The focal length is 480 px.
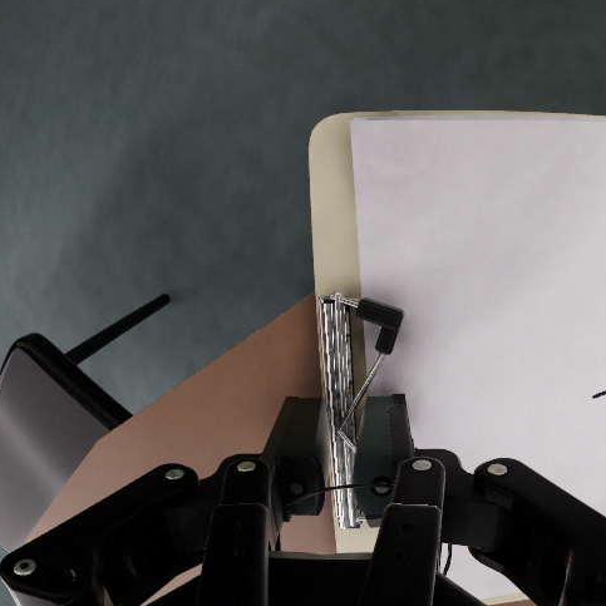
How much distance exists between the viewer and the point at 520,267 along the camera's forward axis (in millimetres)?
153

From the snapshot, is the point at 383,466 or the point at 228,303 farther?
the point at 228,303

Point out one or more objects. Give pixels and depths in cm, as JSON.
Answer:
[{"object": "clipboard clip", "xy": [393, 319], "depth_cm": 15.2}]

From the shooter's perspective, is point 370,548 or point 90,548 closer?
point 90,548

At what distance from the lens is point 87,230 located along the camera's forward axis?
98.0cm

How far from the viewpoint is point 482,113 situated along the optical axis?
0.476 feet

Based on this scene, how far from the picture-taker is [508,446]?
168mm

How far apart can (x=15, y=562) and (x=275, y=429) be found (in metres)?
0.087

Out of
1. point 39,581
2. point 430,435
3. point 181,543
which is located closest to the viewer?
point 39,581

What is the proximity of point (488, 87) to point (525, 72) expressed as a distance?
0.280 ft

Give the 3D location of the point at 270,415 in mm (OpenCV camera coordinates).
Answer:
(-13, 44, 186)

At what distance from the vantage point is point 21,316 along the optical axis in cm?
105.5

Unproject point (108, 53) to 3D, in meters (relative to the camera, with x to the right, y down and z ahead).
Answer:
(-0.441, -0.527, 0.890)

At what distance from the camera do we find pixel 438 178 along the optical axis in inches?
5.94

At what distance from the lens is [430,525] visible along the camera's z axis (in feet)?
0.278

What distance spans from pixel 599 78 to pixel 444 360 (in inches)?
36.82

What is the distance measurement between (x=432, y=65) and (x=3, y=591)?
215.9 centimetres

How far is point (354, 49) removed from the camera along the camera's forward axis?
82.5 cm
